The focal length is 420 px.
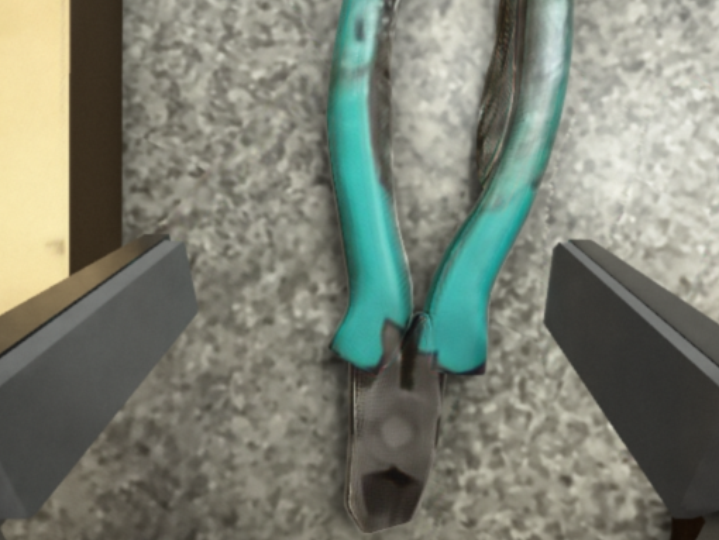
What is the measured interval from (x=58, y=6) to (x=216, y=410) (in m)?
0.109

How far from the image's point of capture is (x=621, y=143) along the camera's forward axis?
0.387 feet

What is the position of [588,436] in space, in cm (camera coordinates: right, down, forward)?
(6.6, 4.8, 11.5)

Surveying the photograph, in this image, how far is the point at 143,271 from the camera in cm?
6.3

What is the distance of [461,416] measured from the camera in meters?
0.118

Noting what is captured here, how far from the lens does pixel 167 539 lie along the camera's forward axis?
4.85 inches

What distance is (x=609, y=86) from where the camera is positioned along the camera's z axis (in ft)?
0.391

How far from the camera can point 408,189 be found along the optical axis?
4.82 inches

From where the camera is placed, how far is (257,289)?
0.409 feet

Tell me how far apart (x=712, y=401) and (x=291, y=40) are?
13.1 centimetres

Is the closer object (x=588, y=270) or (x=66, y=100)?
(x=588, y=270)

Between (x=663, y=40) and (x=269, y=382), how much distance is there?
0.150m

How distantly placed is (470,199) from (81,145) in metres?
0.101

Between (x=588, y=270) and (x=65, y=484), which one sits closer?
(x=588, y=270)

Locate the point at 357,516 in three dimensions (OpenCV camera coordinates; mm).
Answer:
(0, 64, 107)

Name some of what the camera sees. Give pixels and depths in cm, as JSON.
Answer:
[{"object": "teal handled diagonal cutters", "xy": [386, 433], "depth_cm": 10.8}]

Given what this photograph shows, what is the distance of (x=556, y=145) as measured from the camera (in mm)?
120

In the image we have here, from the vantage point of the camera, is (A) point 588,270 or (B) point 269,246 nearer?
(A) point 588,270
